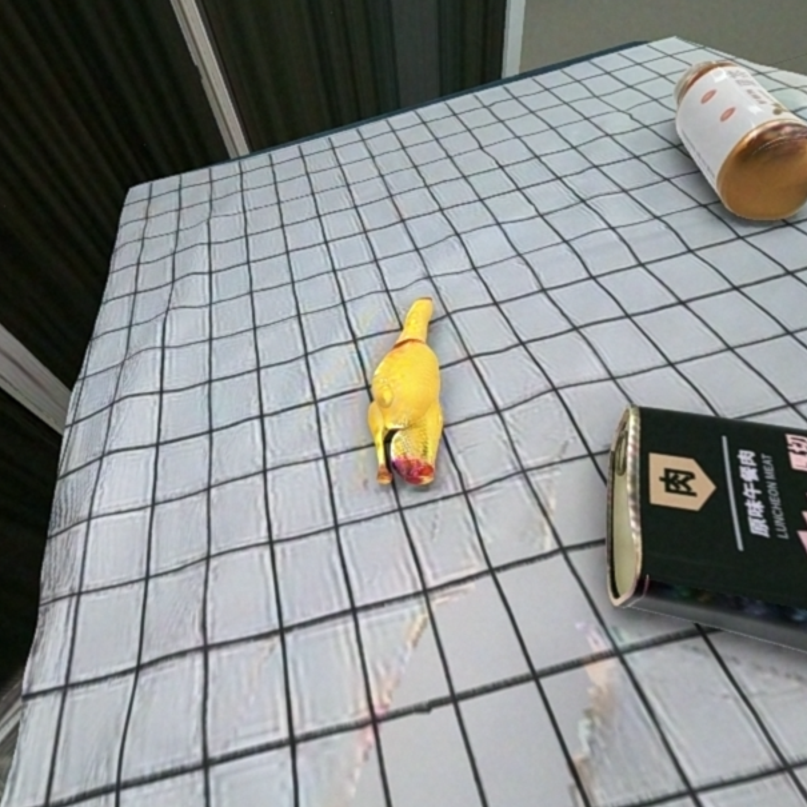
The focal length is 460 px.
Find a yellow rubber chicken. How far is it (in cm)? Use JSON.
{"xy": [415, 439], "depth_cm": 26.9}
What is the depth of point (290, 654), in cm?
22.6
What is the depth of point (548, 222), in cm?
39.8
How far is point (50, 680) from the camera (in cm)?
23.6
